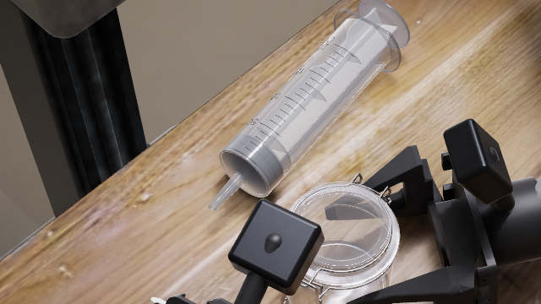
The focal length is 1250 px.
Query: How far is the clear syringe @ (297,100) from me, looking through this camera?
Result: ~0.947 m
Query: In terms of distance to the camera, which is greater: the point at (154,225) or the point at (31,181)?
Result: The point at (31,181)
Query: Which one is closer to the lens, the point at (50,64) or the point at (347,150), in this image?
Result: The point at (347,150)
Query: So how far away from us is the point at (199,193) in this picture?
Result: ~0.962 m
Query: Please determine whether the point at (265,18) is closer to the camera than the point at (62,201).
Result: Nope
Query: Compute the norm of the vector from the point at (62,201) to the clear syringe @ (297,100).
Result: ~0.641 m
